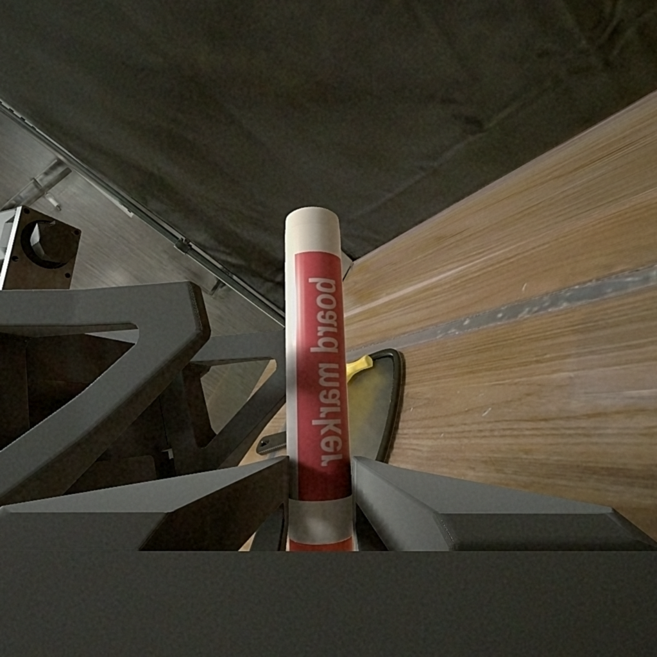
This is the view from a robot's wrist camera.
1. camera to the red marker near [319, 411] distance pls
Report lengths in cm.
10.2 cm
2. Does pixel [297, 351] sit beyond the 7.4 cm mark from the camera?
yes
3. Tell me the depth offset from pixel [541, 461] to pixel [561, 129]. Report lengths in cm.
20.9 cm
4. How far from the camera would you say pixel [389, 411] is in cm?
37.7 cm
5. What distance separates pixel [321, 8] from the camera in cm?
45.6 cm
6. Estimate the distance that separates the red marker near [319, 411] and pixel [607, 281]. Report lengths in cm.
29.5 cm
